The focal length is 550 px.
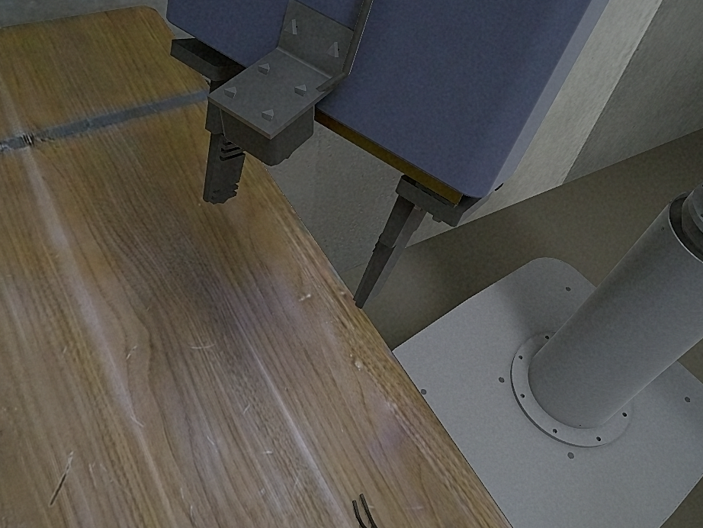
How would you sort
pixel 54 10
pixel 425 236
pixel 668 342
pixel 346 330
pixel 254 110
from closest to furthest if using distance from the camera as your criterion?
pixel 254 110
pixel 346 330
pixel 54 10
pixel 668 342
pixel 425 236

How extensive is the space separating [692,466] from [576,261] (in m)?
0.810

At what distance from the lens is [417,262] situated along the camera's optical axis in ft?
5.519

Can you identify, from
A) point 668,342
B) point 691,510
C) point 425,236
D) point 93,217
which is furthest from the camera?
point 425,236

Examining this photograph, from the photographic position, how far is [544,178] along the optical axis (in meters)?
1.857

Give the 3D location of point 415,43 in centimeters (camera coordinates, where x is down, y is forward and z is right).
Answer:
(-6.8, 17.1, 2.0)

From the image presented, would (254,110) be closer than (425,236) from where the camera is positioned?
Yes

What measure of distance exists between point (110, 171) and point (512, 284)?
37.00 inches

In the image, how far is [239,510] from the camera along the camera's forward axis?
1.339ft

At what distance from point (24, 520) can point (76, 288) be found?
19.6cm

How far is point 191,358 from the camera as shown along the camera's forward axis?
0.476 m

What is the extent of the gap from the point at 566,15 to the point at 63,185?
21.85 inches

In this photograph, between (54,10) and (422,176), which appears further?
(54,10)

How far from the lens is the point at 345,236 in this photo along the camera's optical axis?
149.4cm

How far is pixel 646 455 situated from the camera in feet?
3.482

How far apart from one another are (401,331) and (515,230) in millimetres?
576

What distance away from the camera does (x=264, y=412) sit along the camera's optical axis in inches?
17.89

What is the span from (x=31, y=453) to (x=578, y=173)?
1939mm

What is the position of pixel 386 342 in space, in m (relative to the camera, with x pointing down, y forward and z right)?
(0.213, 1.503, 0.097)

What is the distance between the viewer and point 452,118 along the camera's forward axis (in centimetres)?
17.3

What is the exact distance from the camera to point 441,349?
115.0 centimetres

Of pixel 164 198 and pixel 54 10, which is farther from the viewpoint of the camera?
pixel 54 10

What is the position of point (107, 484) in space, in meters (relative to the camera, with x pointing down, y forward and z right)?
(0.162, 0.409, -0.179)
